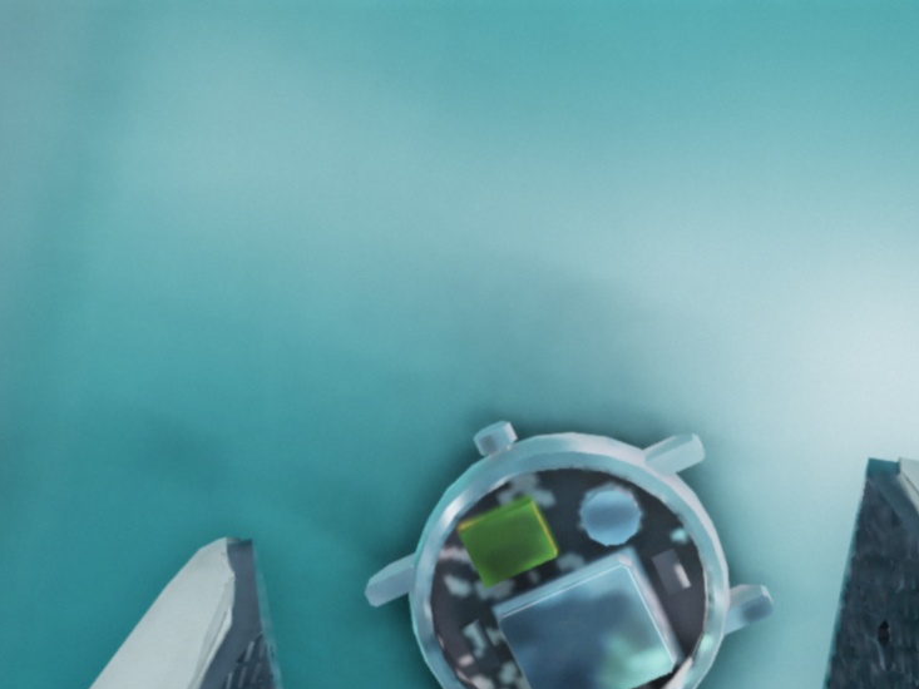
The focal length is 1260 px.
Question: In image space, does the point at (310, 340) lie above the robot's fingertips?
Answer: Yes.

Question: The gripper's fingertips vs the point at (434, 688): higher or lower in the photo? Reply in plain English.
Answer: In the photo, the gripper's fingertips appear higher than the point at (434, 688).

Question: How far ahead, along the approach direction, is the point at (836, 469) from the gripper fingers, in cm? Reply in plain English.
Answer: Roughly 2 centimetres.

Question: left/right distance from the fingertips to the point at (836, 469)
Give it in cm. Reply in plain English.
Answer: My estimate is 3 centimetres right.

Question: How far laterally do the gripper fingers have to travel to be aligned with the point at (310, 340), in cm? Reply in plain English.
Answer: It comes to 3 centimetres left.

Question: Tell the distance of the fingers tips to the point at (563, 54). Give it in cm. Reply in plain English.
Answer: That's about 6 centimetres.

